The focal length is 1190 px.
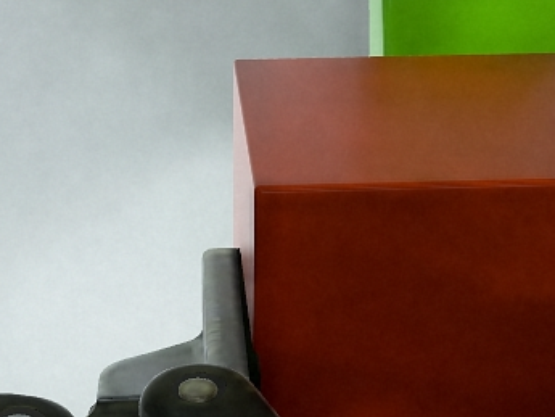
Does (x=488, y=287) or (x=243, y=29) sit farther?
(x=243, y=29)

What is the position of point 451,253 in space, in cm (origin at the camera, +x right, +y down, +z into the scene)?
(1.9, 0.5, 13.2)

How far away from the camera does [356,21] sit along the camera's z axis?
0.293m

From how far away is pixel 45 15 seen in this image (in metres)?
0.285

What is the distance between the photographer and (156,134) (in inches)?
11.79

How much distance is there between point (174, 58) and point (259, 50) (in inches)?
0.83

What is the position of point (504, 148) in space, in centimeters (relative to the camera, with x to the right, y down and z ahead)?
(2.6, -0.7, 13.9)

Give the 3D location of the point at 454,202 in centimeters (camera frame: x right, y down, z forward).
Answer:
(1.9, -0.1, 12.9)

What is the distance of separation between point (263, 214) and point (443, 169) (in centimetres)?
2.1

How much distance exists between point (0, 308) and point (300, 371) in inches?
7.65

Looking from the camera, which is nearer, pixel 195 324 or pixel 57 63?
pixel 57 63

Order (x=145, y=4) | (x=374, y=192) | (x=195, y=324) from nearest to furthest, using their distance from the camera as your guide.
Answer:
1. (x=374, y=192)
2. (x=145, y=4)
3. (x=195, y=324)

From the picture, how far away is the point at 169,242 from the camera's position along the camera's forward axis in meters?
0.311

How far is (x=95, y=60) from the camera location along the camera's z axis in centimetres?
29.1

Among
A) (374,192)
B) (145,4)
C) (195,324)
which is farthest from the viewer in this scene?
(195,324)

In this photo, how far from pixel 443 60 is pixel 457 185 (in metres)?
0.049

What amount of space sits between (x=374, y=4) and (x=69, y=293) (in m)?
0.129

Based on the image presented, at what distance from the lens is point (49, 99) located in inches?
11.55

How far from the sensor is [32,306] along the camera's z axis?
0.315 meters

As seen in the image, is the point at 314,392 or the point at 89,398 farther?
the point at 89,398

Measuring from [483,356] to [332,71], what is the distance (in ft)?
0.165

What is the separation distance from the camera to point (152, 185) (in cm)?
30.5

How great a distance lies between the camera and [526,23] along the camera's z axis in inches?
8.74
